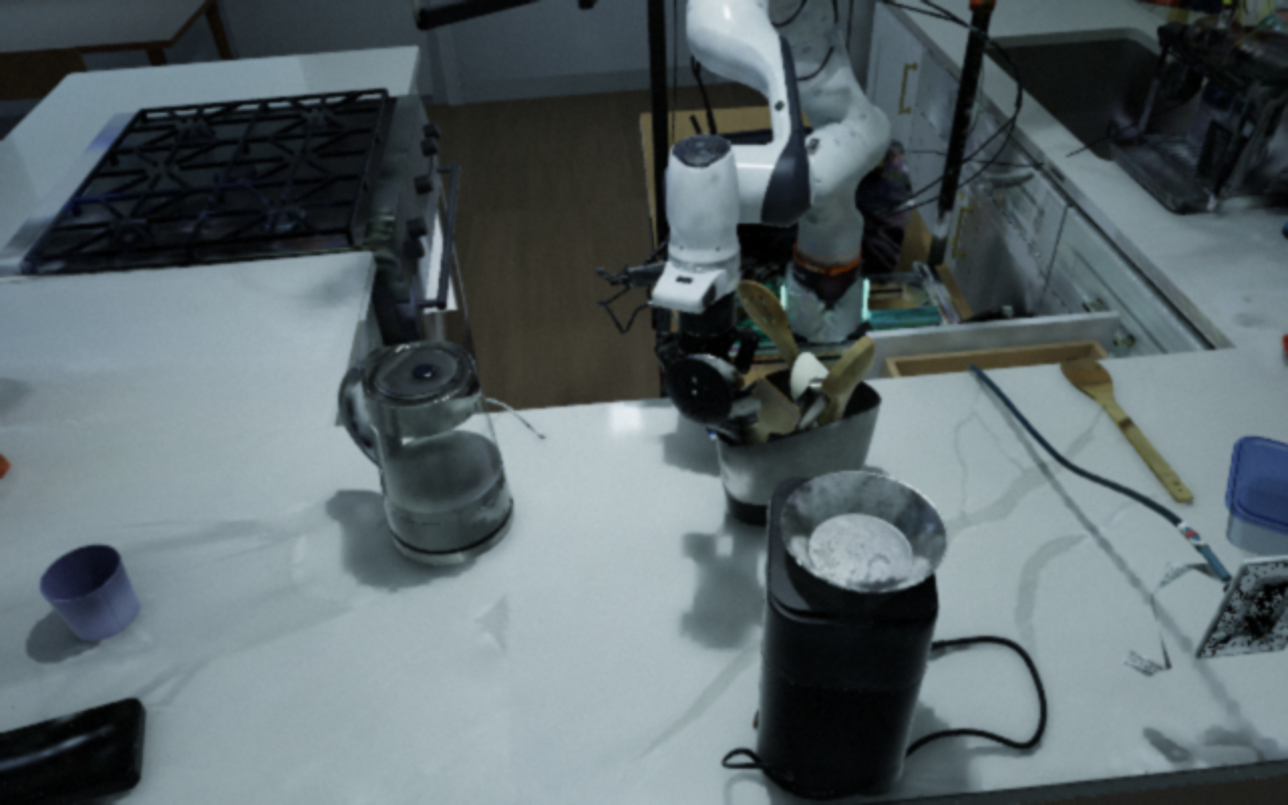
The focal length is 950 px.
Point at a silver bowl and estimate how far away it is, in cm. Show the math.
Location: (892, 540)
Opposite edges: (780, 531), (947, 531)
Apparent span = 947 - 780 = 167 px
Real span ≈ 13.7 cm
Depth = focal length * real span / apparent span = 950 * 13.7 / 167 = 77.9 cm
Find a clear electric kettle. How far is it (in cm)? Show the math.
Location: (423, 441)
Opposite edges: (396, 346), (452, 553)
Apparent span = sqrt((452 - 396)^2 + (553 - 346)^2) = 214 px
Real span ≈ 25.4 cm
Depth = focal length * real span / apparent span = 950 * 25.4 / 214 = 112.8 cm
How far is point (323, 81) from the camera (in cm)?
246.1
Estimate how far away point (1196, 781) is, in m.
0.923
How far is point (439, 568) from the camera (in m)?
1.147
